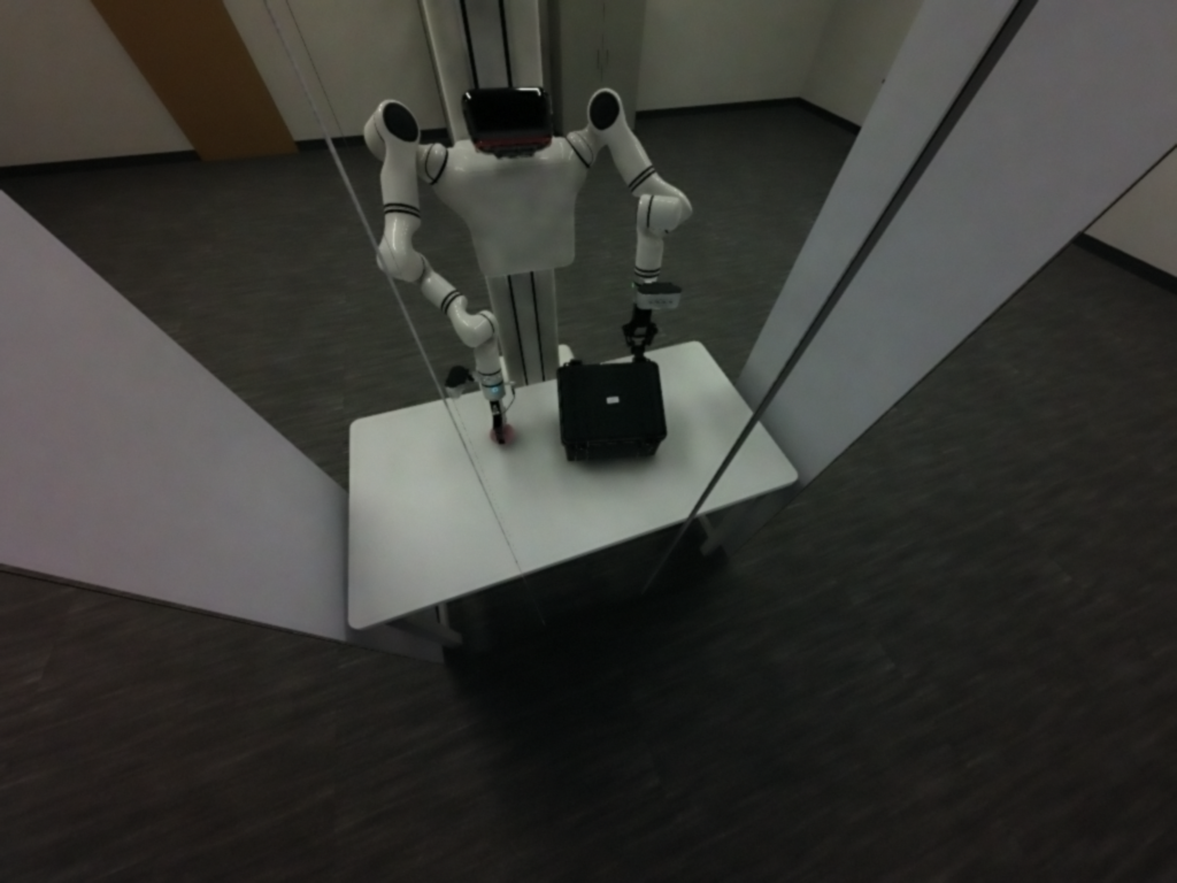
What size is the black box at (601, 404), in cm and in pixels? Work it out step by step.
Real span ≈ 27.3 cm
Endpoints: (558, 409), (663, 398)
Apparent span = sqrt((663 - 558)^2 + (409 - 398)^2) = 106 px
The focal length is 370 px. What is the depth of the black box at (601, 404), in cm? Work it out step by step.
Distance = focal length * real span / apparent span = 370 * 27.3 / 106 = 95.3 cm
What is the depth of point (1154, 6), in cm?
39.4
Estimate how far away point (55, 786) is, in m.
1.19
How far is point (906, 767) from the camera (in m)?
1.26
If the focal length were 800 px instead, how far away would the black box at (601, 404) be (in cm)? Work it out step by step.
Distance = focal length * real span / apparent span = 800 * 27.3 / 106 = 206.0 cm
